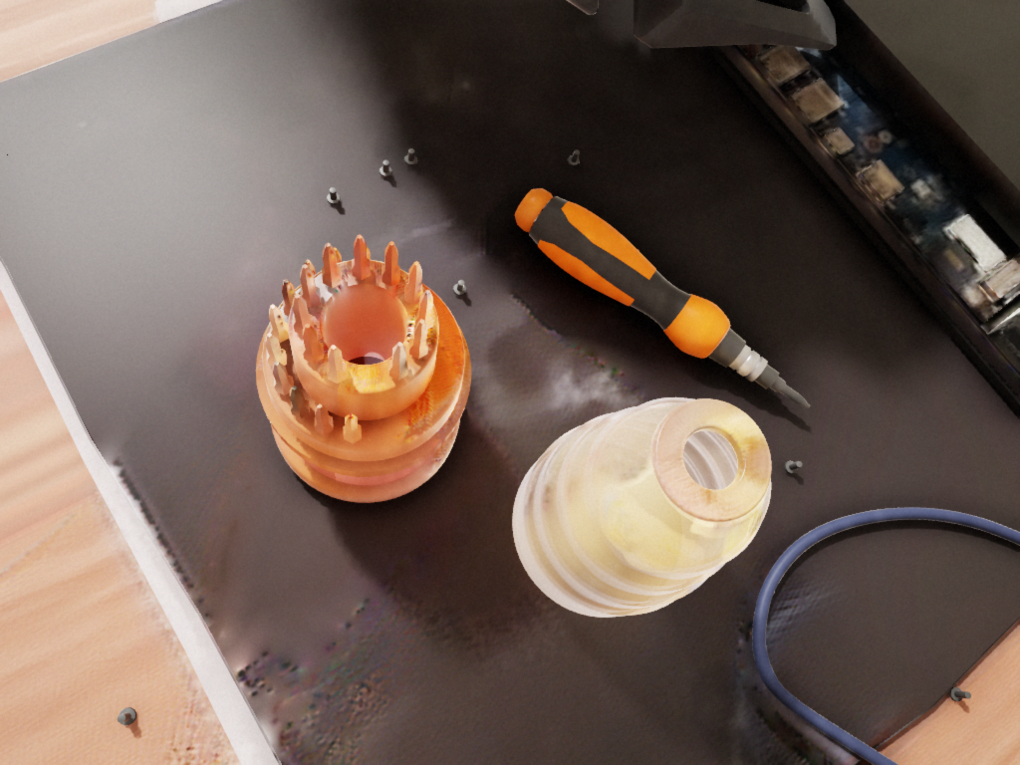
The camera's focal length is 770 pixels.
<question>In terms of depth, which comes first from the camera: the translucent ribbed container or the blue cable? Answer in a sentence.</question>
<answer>The translucent ribbed container is nearer.</answer>
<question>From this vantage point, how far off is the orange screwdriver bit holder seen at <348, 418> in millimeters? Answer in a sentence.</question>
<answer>That's 161 mm.</answer>
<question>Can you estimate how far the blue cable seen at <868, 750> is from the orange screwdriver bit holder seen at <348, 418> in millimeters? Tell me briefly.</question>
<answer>Around 173 mm, point to point.</answer>
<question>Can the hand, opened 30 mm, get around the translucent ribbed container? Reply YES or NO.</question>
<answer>NO</answer>
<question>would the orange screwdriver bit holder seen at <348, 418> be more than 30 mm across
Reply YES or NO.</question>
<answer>YES</answer>
